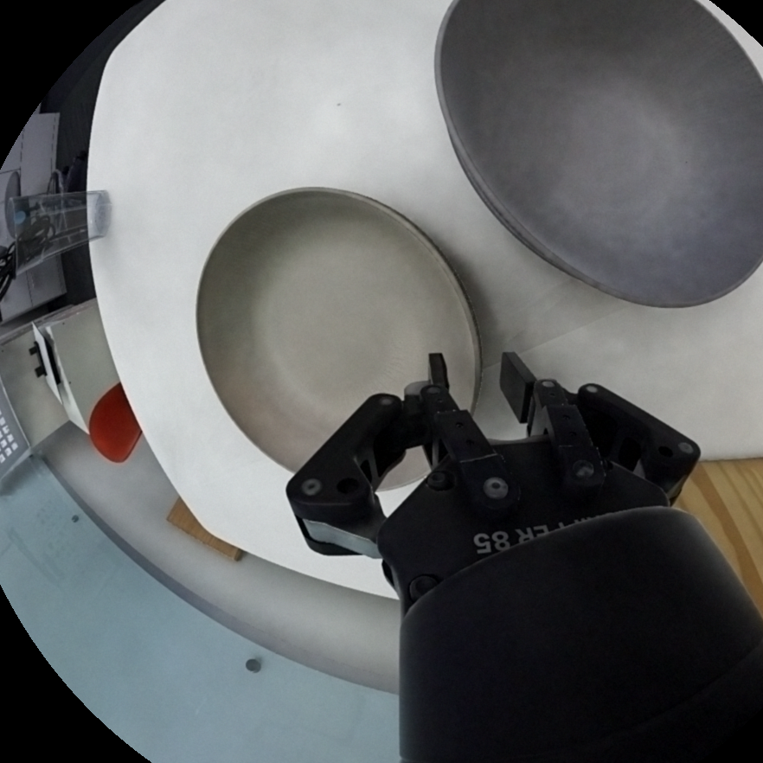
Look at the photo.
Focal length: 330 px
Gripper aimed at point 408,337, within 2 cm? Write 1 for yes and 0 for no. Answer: 0
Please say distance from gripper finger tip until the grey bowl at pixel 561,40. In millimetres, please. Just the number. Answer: 201
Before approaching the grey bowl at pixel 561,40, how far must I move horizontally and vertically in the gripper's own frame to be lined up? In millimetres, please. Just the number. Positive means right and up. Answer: (49, 195)
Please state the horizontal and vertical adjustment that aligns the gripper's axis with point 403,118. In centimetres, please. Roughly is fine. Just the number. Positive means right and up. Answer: (-4, 15)
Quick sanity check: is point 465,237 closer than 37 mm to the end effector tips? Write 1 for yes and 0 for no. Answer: 0
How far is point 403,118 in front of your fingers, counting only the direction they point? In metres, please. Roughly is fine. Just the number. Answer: 0.07
